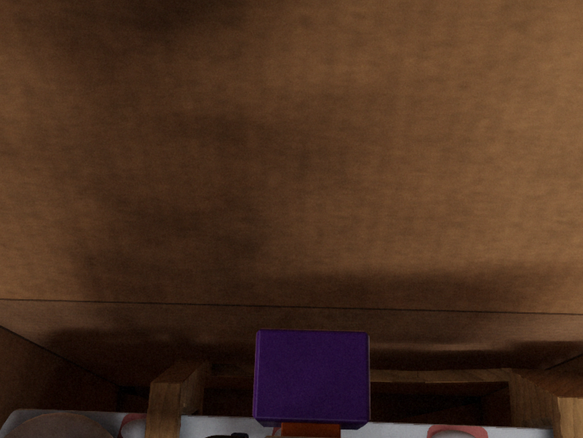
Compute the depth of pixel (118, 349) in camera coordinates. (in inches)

11.1

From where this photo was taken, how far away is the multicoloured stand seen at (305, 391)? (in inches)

4.1

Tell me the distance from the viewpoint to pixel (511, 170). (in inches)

6.2

